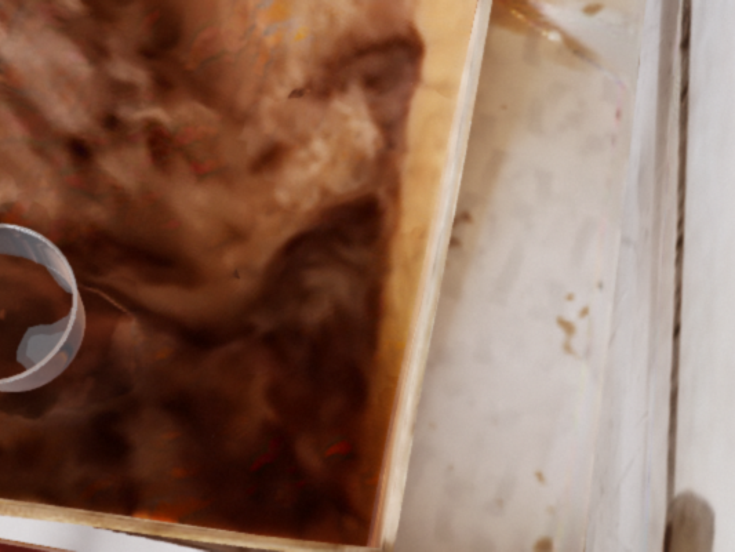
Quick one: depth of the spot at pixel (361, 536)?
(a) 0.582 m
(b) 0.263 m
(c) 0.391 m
c
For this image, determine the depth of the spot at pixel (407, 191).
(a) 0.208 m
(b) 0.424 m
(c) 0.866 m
b
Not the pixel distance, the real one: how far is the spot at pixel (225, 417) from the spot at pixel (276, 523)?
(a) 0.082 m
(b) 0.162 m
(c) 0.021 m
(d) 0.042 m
d
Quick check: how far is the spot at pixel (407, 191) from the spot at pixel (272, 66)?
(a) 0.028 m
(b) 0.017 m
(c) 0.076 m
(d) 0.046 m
c
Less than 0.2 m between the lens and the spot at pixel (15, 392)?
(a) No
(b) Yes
a
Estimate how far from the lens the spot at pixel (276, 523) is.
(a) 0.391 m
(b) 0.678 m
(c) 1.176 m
a
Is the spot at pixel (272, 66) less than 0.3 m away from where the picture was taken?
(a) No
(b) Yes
a
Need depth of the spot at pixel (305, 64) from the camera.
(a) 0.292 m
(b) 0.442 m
b
